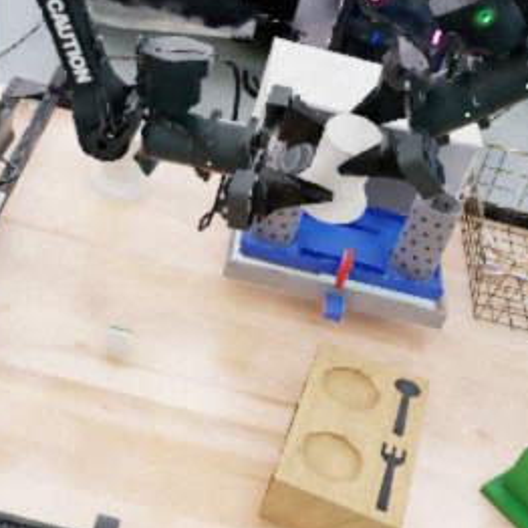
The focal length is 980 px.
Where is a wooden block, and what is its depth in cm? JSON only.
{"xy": [339, 450], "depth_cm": 98.9}
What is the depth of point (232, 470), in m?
1.013
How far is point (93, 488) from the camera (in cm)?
95.8
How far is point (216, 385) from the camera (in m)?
1.102
